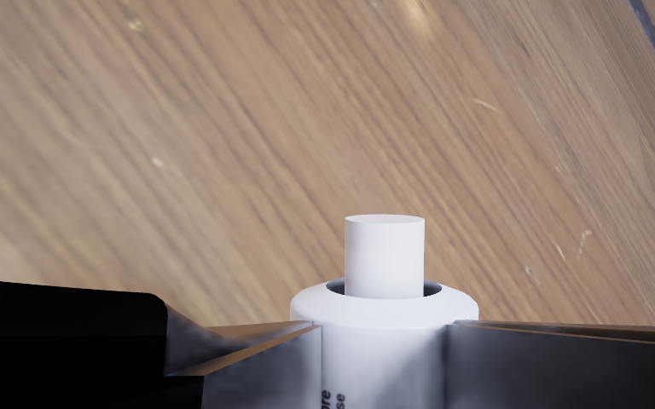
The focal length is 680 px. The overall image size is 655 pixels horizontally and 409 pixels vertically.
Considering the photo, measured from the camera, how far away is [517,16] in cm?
28.5

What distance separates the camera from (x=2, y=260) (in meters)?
0.13

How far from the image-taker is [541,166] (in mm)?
267

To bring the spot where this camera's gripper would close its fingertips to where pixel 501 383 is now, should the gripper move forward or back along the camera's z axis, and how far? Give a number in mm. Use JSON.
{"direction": "back", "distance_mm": 36}

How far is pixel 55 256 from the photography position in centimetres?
13.5

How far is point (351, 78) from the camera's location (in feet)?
0.68

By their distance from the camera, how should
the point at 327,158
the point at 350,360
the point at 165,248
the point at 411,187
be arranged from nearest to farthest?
1. the point at 350,360
2. the point at 165,248
3. the point at 327,158
4. the point at 411,187

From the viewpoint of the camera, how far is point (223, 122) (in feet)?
0.56

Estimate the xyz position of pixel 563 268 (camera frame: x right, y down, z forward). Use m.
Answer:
(0.090, 0.025, 0.260)

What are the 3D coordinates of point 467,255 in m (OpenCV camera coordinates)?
(0.046, 0.017, 0.223)

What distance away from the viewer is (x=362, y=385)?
7.6cm

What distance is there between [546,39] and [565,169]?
0.06m

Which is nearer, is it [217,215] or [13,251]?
[13,251]

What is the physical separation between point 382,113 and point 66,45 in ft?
0.32

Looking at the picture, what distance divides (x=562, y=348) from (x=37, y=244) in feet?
0.38

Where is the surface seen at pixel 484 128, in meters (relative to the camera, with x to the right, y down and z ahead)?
(0.058, -0.028, 0.248)

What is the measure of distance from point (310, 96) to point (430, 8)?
7.7cm

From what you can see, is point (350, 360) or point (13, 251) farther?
point (13, 251)

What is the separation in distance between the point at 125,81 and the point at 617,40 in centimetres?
28.1

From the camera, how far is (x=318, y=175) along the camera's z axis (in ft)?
0.61

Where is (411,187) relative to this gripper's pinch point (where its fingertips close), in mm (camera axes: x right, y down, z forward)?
(21, -25, 121)

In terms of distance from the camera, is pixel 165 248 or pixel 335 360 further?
pixel 165 248

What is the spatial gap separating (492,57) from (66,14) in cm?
16.7

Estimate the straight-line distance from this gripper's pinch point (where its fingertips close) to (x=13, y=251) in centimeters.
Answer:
7.7

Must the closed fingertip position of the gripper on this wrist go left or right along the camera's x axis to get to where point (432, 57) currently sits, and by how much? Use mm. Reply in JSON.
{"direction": "right", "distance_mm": 31}

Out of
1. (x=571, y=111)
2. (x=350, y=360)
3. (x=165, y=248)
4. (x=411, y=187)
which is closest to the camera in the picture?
(x=350, y=360)

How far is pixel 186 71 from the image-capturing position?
0.17 m
